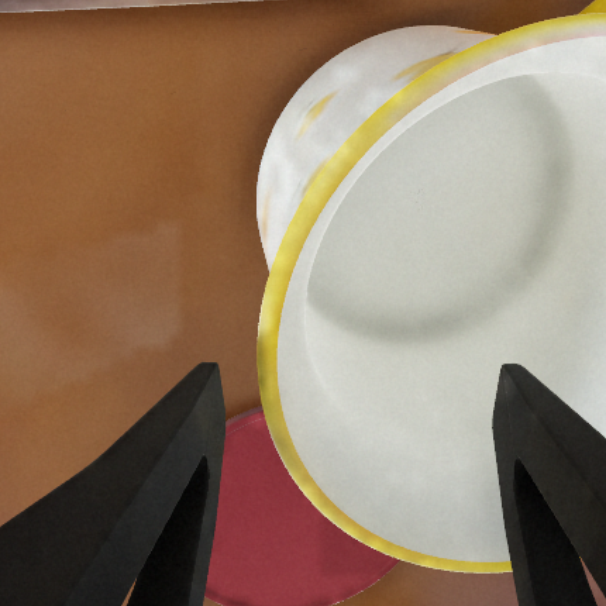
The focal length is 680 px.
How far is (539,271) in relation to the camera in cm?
19.3

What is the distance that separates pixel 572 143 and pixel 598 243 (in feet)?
0.090

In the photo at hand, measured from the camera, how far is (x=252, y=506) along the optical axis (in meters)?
0.226

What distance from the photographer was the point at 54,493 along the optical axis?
0.072 metres

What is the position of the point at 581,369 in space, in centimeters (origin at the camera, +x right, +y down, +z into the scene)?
(6.7, 1.6, 16.1)

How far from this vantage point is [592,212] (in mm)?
174

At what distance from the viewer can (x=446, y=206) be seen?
0.612ft

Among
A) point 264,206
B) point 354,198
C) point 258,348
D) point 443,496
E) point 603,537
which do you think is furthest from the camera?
point 354,198

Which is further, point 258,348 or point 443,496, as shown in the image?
point 443,496

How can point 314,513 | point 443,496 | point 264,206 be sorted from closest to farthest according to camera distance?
point 443,496 < point 264,206 < point 314,513

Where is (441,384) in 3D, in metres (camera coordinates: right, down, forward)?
(0.036, 0.021, 0.177)

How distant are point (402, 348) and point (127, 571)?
131 mm

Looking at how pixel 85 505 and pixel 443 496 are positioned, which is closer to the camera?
pixel 85 505

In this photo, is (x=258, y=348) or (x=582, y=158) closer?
(x=258, y=348)

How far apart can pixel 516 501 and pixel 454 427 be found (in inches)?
2.41

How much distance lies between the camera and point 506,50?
0.291ft

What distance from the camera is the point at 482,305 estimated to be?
0.654 ft

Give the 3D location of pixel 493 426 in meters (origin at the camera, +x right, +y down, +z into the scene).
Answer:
(0.032, 0.021, 0.113)

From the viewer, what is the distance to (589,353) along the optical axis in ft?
0.532

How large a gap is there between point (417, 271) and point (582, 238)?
45mm

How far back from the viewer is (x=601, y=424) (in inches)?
5.77

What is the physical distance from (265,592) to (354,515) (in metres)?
0.138

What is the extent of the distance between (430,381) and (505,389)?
0.241 feet
